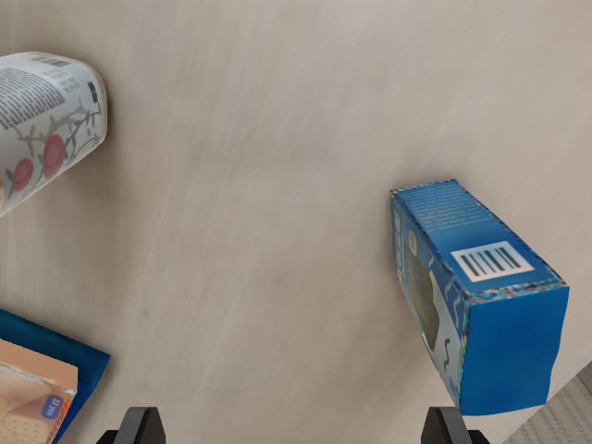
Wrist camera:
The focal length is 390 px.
Looking at the blue box at pixel (498,351) and the spot at pixel (344,314), the one further back is the spot at pixel (344,314).
The camera sees the spot at pixel (391,257) at a depth of 34 centimetres.
Measured from the camera, the spot at pixel (474,258) is 21 centimetres away.
Relative to the camera, the spot at pixel (281,223) sits at a depth of 32 centimetres.
The Euclidean distance from the spot at pixel (474,258) to the blue box at pixel (498,351) measures 5 centimetres.
The spot at pixel (433,5) lies at roughly 24 centimetres from the camera.
The distance between the camera and the spot at pixel (81,229) comes out to 32 centimetres.
The spot at pixel (391,257) and the spot at pixel (366,81) are 15 centimetres apart.
